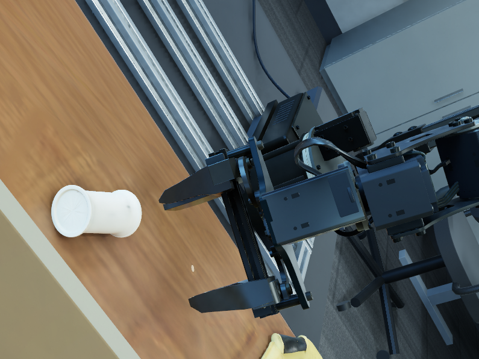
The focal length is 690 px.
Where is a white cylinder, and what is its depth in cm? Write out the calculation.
Location: (121, 211)
Edge pixels: (51, 210), (141, 211)
Span in pixels = √((141 − 51)² + (211 − 210)²) = 90 px
Actual span ≈ 5.7 cm
Depth = focal length × actual span ÷ span in pixels = 690 × 5.7 ÷ 90 = 43.7 cm
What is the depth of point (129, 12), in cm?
69.0
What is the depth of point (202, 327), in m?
0.500
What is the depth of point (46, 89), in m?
0.441
